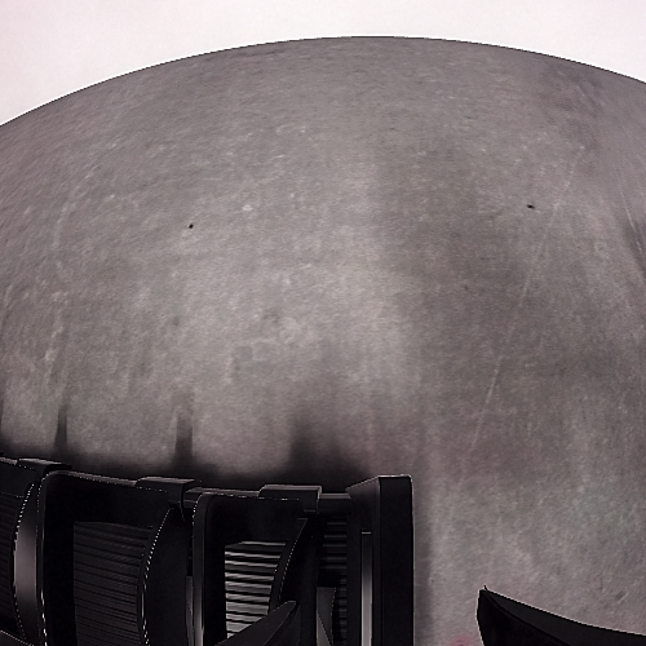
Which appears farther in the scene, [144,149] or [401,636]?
[144,149]

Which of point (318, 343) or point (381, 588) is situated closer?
point (381, 588)

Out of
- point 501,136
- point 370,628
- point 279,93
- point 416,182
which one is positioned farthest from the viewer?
point 279,93

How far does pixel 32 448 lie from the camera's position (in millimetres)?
173

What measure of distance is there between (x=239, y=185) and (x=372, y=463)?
0.19 m

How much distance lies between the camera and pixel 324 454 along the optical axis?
6.60 inches

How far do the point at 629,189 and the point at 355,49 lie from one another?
29.8 centimetres

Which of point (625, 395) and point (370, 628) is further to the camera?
point (625, 395)

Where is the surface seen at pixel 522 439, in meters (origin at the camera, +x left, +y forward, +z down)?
(-0.095, 0.163, 0.055)

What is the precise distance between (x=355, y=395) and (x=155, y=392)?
102mm

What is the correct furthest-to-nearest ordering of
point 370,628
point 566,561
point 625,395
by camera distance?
1. point 625,395
2. point 566,561
3. point 370,628

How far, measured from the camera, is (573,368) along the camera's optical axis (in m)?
0.18

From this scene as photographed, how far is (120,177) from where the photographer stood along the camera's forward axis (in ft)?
0.88

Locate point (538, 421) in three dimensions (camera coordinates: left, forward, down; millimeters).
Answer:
(-105, 166, 48)

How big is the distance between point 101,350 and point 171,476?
0.09m

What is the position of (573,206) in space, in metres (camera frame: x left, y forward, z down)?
(-0.176, 0.230, -0.086)

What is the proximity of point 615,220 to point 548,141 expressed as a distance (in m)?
0.09

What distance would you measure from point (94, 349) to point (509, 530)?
0.24 m

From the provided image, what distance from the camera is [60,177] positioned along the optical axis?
0.919ft

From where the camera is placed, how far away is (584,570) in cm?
12.9

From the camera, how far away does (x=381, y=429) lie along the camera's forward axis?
6.73 inches

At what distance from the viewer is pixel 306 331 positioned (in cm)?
19.6

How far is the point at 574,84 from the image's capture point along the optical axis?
31.7cm
